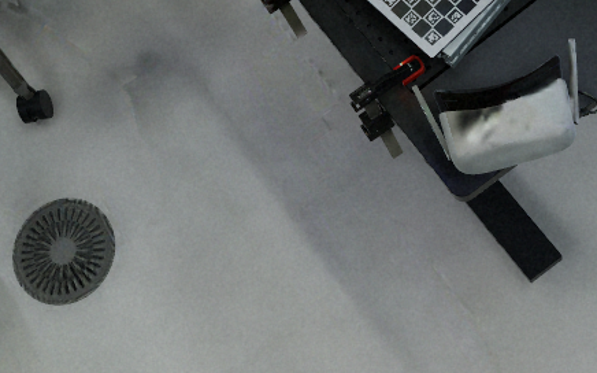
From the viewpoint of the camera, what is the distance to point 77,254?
2.37 meters

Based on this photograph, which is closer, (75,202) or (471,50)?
(471,50)

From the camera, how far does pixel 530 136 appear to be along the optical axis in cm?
134.3

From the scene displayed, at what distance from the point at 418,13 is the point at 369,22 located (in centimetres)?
8.8

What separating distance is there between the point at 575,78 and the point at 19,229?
1423 mm

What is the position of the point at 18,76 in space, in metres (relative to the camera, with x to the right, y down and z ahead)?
(-0.590, -0.232, 2.419)

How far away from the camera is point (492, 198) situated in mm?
2124

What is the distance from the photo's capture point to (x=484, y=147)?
1.36m

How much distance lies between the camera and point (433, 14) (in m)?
1.45

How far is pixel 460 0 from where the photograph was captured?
1448mm

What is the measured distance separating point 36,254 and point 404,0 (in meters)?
1.22

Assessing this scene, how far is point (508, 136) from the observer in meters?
1.35

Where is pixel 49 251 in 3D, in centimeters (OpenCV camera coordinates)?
(-52.2, 13.7, 238.9)

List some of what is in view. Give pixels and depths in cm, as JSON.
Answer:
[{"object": "vr headset", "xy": [547, 106], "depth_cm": 134.3}]

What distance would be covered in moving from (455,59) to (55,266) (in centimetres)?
120.7

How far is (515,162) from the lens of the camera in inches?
55.10

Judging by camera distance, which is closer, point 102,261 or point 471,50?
point 471,50
